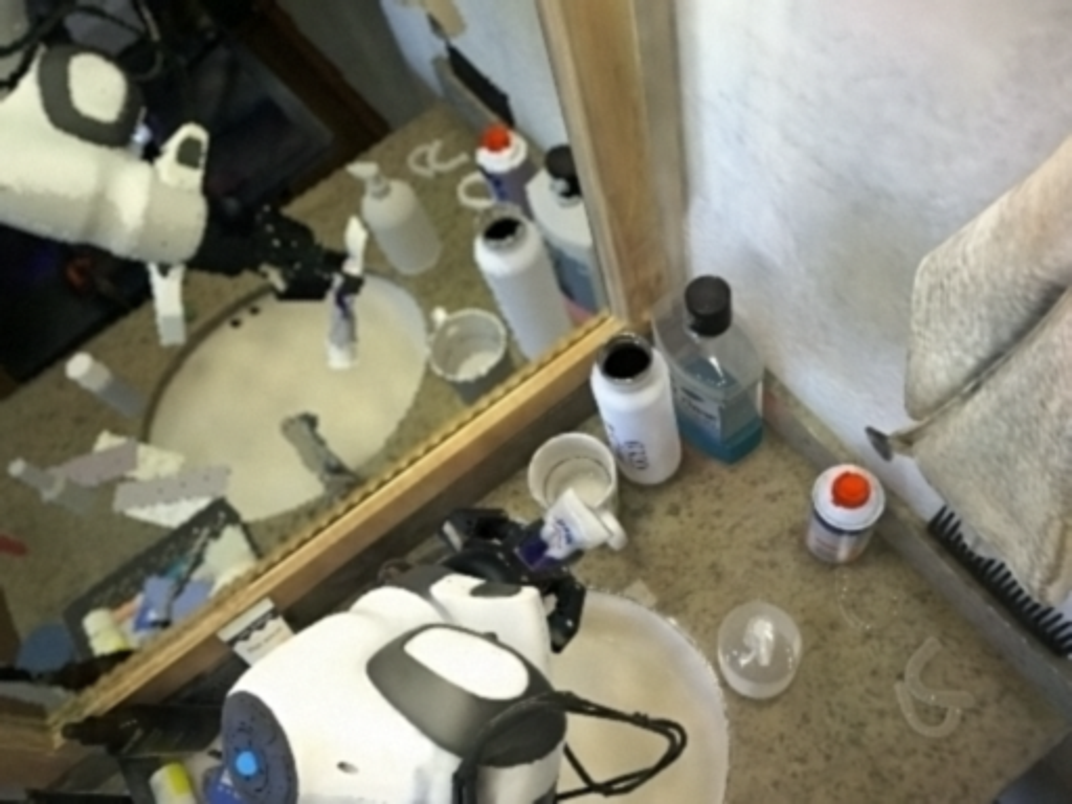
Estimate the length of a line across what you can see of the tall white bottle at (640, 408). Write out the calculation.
True size ≈ 6.7 cm
Edges: (603, 416), (671, 403)
Size in pixels = sqrt((671 - 603)^2 + (416 - 403)^2) = 69 px
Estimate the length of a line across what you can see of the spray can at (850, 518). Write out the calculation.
True size ≈ 6.3 cm
Edges: (810, 498), (872, 529)
Size in pixels = sqrt((872 - 810)^2 + (529 - 498)^2) = 69 px
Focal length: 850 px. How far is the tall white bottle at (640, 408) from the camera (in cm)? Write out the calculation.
Distance = focal length * true size / size in pixels = 850 * 6.7 / 69 = 82.5 cm
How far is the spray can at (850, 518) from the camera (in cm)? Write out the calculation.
Distance = focal length * true size / size in pixels = 850 * 6.3 / 69 = 77.6 cm
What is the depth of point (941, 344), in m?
0.49
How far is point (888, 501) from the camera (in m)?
0.84
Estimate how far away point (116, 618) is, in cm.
77.6
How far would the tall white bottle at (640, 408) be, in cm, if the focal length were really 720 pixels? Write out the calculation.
Distance = focal length * true size / size in pixels = 720 * 6.7 / 69 = 69.9 cm
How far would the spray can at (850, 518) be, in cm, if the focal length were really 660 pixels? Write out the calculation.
Distance = focal length * true size / size in pixels = 660 * 6.3 / 69 = 60.3 cm
